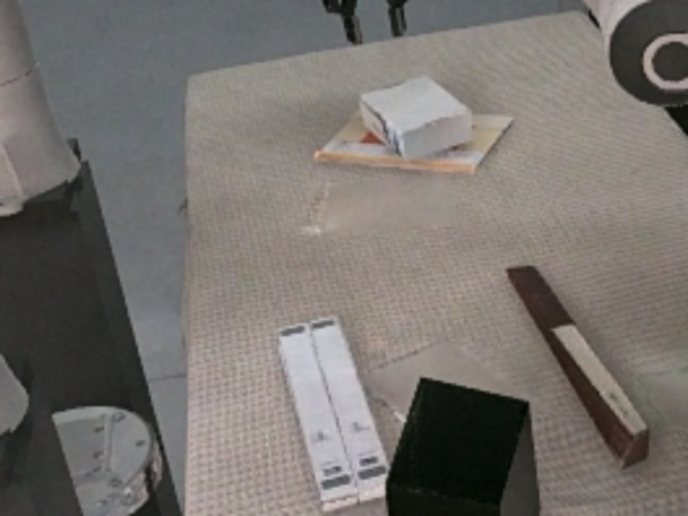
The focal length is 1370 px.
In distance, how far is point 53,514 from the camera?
4.240 ft

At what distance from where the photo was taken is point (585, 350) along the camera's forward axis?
3.958ft

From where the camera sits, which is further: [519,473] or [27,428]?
[27,428]

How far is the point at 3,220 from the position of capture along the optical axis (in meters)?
1.629

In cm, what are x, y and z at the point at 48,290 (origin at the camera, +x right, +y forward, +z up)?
(-35.6, 169.5, -3.9)

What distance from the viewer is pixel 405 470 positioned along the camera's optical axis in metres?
0.978

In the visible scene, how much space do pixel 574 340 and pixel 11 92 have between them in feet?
2.426

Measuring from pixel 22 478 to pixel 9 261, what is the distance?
1.675 feet

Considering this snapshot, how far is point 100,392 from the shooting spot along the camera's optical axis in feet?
5.815

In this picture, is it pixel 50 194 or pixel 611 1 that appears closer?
pixel 611 1

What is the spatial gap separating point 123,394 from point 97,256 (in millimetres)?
185

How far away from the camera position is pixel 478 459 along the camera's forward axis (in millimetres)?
974

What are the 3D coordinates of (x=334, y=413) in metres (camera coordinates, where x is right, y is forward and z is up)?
(-0.008, 1.199, -0.135)

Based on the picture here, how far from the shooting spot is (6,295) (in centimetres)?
169.5

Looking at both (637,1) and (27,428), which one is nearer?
(637,1)

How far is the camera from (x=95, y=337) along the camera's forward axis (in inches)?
68.21

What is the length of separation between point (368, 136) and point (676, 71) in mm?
725
